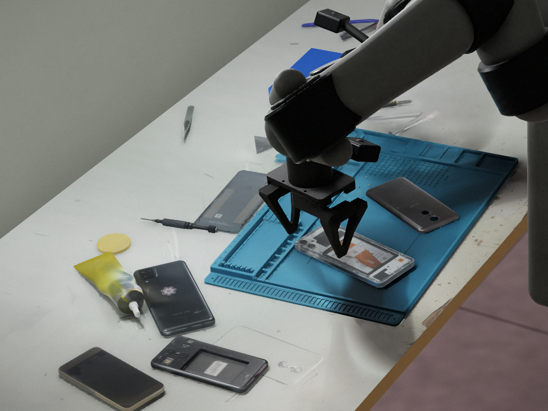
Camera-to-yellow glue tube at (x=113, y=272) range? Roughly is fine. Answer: 267 centimeters
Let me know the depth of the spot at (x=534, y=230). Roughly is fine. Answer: 233 centimeters
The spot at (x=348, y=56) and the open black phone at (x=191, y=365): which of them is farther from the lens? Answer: The open black phone at (x=191, y=365)
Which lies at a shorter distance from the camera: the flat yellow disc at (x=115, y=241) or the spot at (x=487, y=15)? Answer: The spot at (x=487, y=15)
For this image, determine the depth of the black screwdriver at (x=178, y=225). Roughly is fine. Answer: 279 centimeters
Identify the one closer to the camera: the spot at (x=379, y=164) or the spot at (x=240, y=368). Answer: The spot at (x=240, y=368)
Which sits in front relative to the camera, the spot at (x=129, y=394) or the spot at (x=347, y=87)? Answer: The spot at (x=347, y=87)
